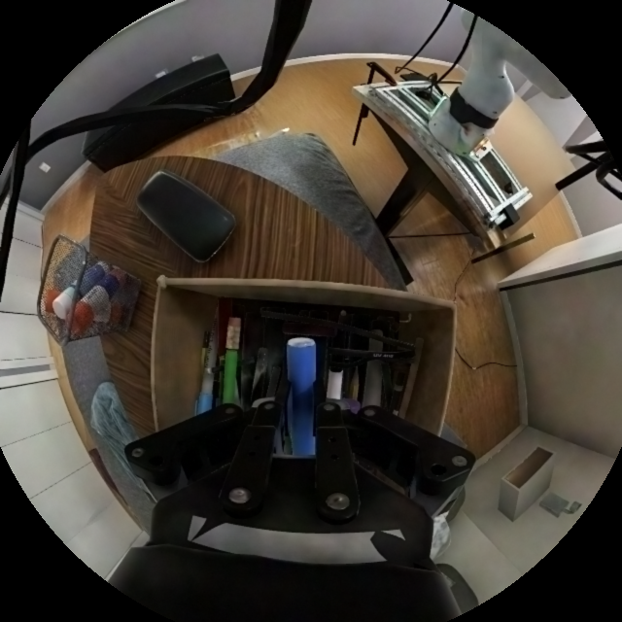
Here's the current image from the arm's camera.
In this image, the depth of the mesh cup at (132,301) is roughly 23.7 cm.
The distance between the lens and the black case at (202,216) is 20.8 cm.
In this image, the depth of the spot at pixel (474,496) is roughly 85.2 cm.
Measured point to point, the black case at (202,216) and the mesh cup at (132,301) are 14.6 cm apart.
Measured from the camera, the spot at pixel (468,119) is 29.5 cm away.
The camera is separated from the spot at pixel (155,184) by 21.0 cm.
When the spot at pixel (252,508) and the spot at pixel (421,262) are compared by camera distance, the farther is the spot at pixel (421,262).
